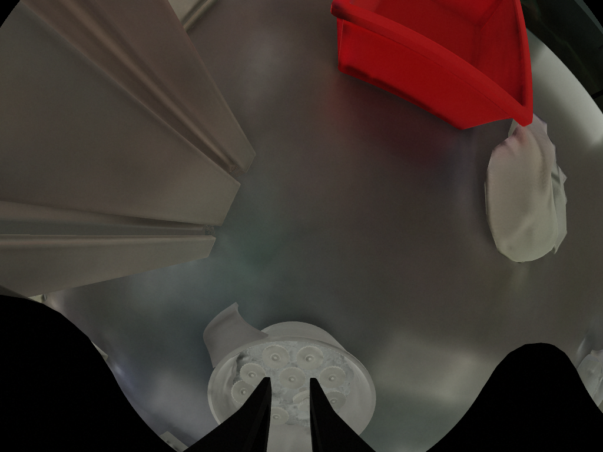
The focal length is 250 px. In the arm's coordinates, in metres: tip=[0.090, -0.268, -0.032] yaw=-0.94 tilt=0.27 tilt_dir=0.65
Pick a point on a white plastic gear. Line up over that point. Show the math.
White plastic gear: at (292, 375)
Spot straight below the gripper: (291, 371)
Offset right in the image ≈ 0.001 m
Offset up in the image ≈ -0.003 m
Image right, in the arm's axes = (cos(yaw), sin(yaw)) = (cos(-0.94), sin(-0.94)) = (0.590, -0.808)
Image up, in the arm's axes = (-sin(yaw), cos(yaw)) = (0.808, 0.590)
Move = offset right × image right + offset up × image up = 0.001 × (0.590, -0.808) + (-0.003) × (0.808, 0.590) = (-0.002, -0.003) m
Target = tip + move = (0.090, -0.268) + (-0.002, -0.003) = (0.088, -0.271) m
Distance to move = √((-0.002)² + (-0.003)²) = 0.004 m
Already lined up (within 0.02 m)? 0.004 < 0.02, so yes
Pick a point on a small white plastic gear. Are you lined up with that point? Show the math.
Small white plastic gear: at (306, 361)
Spot straight below the gripper: (291, 371)
Offset right in the image ≈ 0.009 m
Offset up in the image ≈ 0.007 m
Image right, in the arm's axes = (cos(yaw), sin(yaw)) = (cos(-0.94), sin(-0.94)) = (0.590, -0.808)
Image up, in the arm's axes = (-sin(yaw), cos(yaw)) = (0.808, 0.590)
Move = offset right × image right + offset up × image up = 0.009 × (0.590, -0.808) + 0.007 × (0.808, 0.590) = (0.011, -0.003) m
Target = tip + move = (0.090, -0.268) + (0.011, -0.003) = (0.101, -0.271) m
Distance to move = √(0.011² + (-0.003)²) = 0.011 m
Lined up (within 0.02 m)? 0.011 < 0.02, so yes
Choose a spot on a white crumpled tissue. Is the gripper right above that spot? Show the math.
White crumpled tissue: at (517, 211)
Spot straight below the gripper: (291, 371)
Offset right in the image ≈ 0.156 m
Offset up in the image ≈ 0.094 m
Image right, in the arm's axes = (cos(yaw), sin(yaw)) = (cos(-0.94), sin(-0.94)) = (0.590, -0.808)
Image up, in the arm's axes = (-sin(yaw), cos(yaw)) = (0.808, 0.590)
Move = offset right × image right + offset up × image up = 0.156 × (0.590, -0.808) + 0.094 × (0.808, 0.590) = (0.168, -0.071) m
Target = tip + move = (0.090, -0.268) + (0.168, -0.071) = (0.258, -0.339) m
Distance to move = √(0.168² + (-0.071)²) = 0.182 m
Lined up (within 0.02 m)? 0.182 ≥ 0.02, so no
